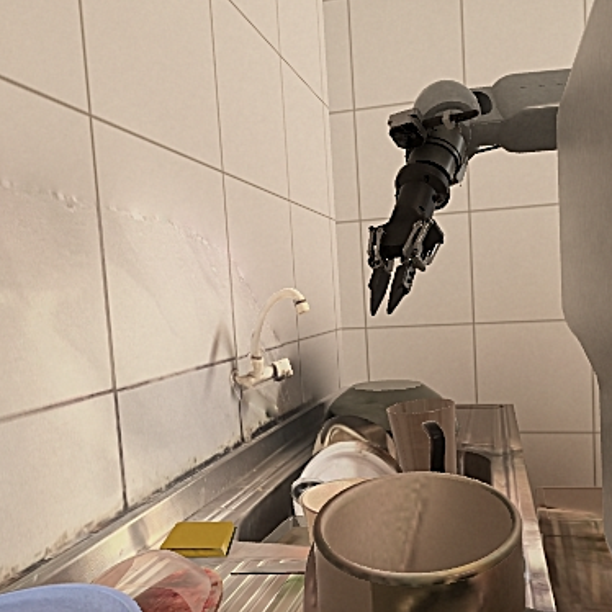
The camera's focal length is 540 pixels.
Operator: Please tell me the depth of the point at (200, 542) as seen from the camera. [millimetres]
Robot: 724
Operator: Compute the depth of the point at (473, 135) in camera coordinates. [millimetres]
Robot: 705
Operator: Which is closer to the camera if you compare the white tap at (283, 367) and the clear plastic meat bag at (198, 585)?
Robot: clear plastic meat bag
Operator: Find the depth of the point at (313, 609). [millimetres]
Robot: 241
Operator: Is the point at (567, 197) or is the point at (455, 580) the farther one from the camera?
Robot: point at (567, 197)
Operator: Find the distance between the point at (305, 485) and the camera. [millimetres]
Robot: 934
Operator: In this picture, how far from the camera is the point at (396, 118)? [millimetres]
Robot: 666
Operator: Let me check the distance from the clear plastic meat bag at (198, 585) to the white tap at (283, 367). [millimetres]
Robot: 524
